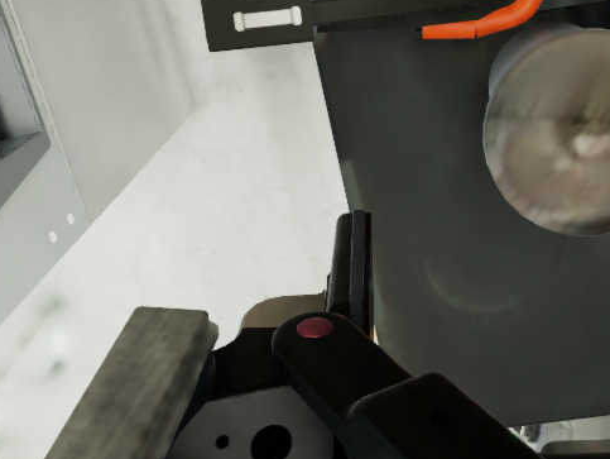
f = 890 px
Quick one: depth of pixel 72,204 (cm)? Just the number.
66.7
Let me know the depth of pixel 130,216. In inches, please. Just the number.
43.5
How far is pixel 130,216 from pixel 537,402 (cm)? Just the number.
82.1
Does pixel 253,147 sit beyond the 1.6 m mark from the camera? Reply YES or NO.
NO
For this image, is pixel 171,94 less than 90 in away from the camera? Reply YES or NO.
YES
